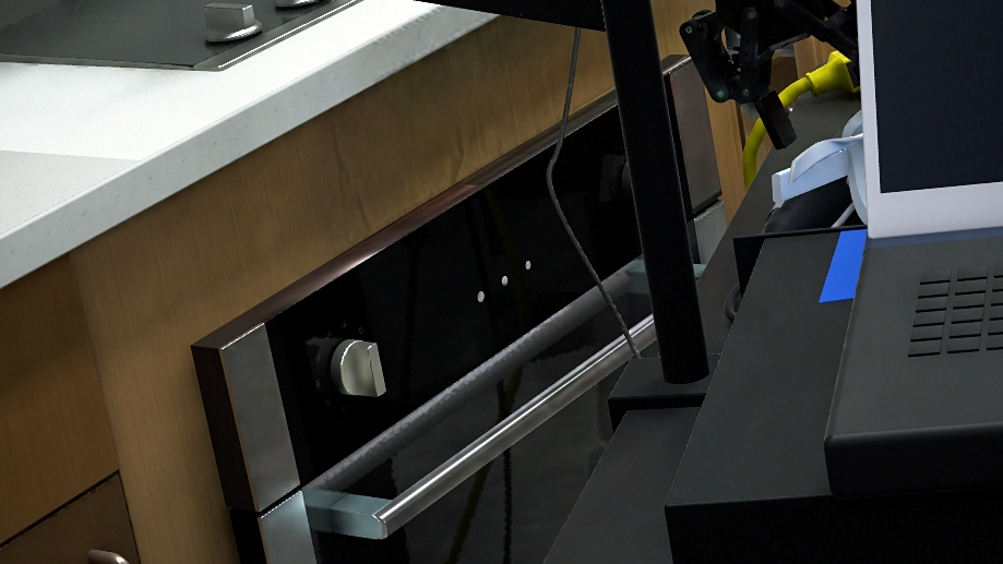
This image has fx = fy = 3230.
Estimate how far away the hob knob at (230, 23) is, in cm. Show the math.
Physical size: about 3.9 cm
Endpoints: (206, 23), (260, 23)
Size in pixels = 260 - 206 = 54 px
Distance from the camera = focal length * physical size / size in pixels = 3230 * 3.9 / 54 = 233.3 cm
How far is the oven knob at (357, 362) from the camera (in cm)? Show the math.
Physical size: about 3.7 cm
Endpoints: (357, 340), (357, 394)
Size in pixels = 394 - 340 = 54 px
Distance from the camera = focal length * physical size / size in pixels = 3230 * 3.7 / 54 = 221.3 cm
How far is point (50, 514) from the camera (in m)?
2.021
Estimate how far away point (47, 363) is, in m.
2.002
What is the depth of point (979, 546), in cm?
151.5
